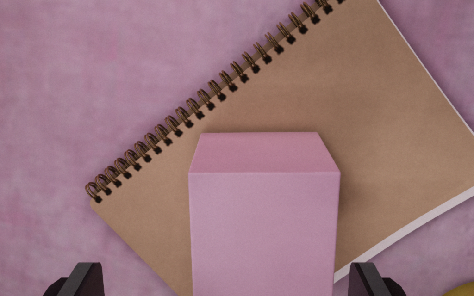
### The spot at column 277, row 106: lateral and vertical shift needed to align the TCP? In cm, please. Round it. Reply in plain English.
Depth aside, aligning with the spot at column 277, row 106 needs a move of 3 cm right and 4 cm up.

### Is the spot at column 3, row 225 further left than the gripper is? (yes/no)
Yes

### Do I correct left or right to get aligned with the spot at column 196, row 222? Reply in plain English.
Measured against the claw, the spot at column 196, row 222 lies left.

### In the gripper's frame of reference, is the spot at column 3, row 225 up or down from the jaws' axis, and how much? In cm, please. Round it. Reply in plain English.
The up/down offset of the spot at column 3, row 225 from the tool axis, in the gripper's own frame, is 4 cm down.

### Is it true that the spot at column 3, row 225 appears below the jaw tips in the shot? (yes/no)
No.

